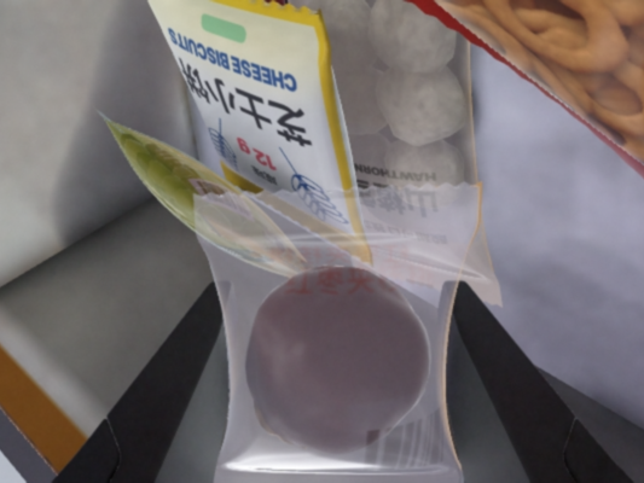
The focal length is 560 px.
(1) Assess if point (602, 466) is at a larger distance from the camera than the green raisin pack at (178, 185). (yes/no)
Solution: no
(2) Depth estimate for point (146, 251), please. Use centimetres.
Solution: Close to 19.9 cm.
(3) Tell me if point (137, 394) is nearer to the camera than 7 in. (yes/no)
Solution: yes
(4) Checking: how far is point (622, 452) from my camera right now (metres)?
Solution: Close to 0.145 m.
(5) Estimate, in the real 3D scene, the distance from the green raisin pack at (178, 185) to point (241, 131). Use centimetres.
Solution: My estimate is 2.6 cm.
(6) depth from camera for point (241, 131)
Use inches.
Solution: Depth: 5.8 in.
